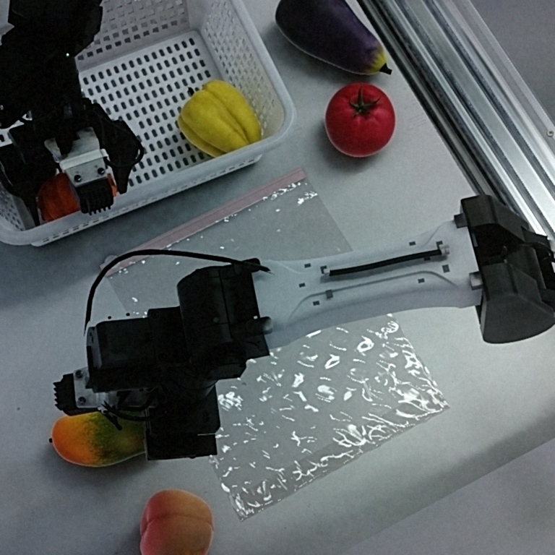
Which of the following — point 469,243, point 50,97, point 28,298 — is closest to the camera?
point 469,243

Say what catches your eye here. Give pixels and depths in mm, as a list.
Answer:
- white plastic basket (284, 112): 1511 mm
- yellow bell pepper (218, 107): 1542 mm
- long purple eggplant (327, 21): 1594 mm
- red tomato (358, 126): 1556 mm

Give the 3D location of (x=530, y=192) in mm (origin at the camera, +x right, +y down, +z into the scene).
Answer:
(282, -95, 1580)

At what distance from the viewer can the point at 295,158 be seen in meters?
1.61

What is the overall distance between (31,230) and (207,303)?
0.38 meters

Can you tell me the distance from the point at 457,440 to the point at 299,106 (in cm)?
42.9

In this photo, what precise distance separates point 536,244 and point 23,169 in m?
0.59

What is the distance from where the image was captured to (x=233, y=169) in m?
1.58

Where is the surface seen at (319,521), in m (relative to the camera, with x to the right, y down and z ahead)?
(0.043, 0.249, 1.449)

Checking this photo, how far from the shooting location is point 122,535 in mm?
1442

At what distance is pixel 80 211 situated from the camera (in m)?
1.46

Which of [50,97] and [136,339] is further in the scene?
[50,97]

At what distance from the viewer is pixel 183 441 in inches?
51.08

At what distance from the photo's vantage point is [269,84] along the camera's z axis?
5.020 feet

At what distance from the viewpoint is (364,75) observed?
164.8 cm

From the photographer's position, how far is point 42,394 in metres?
1.50

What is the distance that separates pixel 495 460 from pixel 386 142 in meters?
0.37
